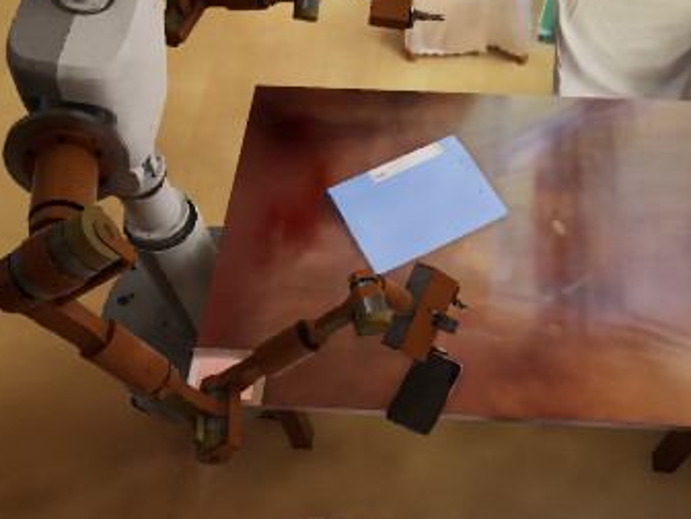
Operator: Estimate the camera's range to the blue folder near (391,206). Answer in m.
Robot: That's 1.64 m.
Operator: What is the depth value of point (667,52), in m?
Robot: Its depth is about 2.01 m.
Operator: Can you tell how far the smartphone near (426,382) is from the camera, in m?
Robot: 1.43 m or so.
